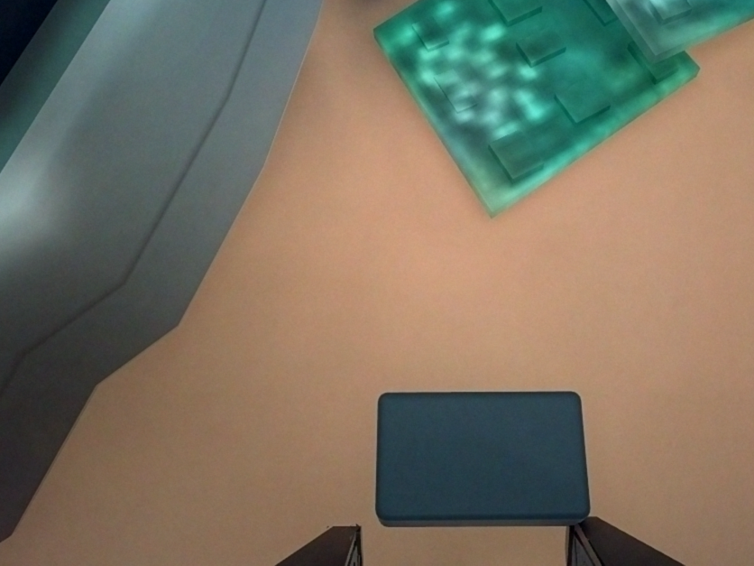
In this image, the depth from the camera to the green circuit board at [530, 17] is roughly 5.6 inches.
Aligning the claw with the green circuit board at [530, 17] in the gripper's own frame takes 0.5 inches to the right and 1.5 inches up.
